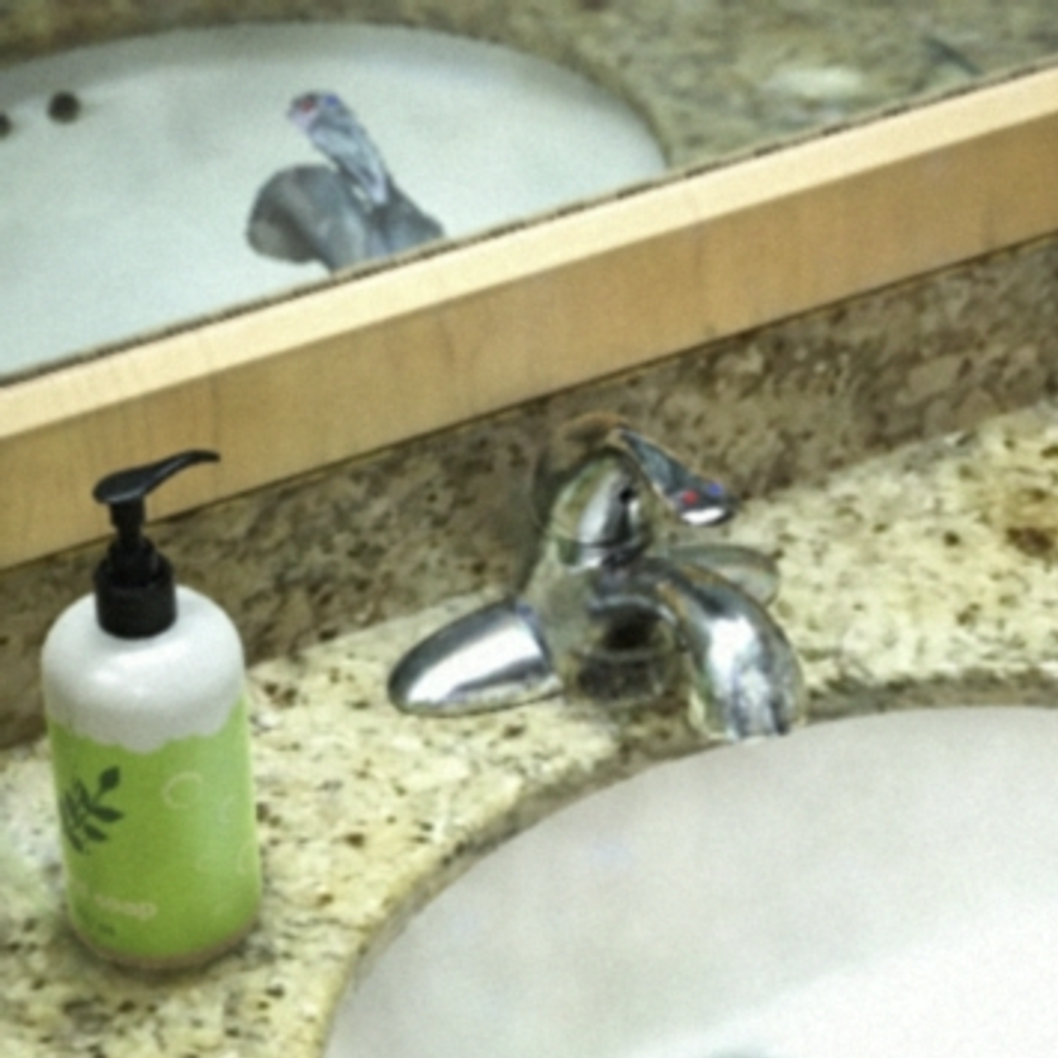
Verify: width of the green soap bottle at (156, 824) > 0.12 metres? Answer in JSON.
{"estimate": false}
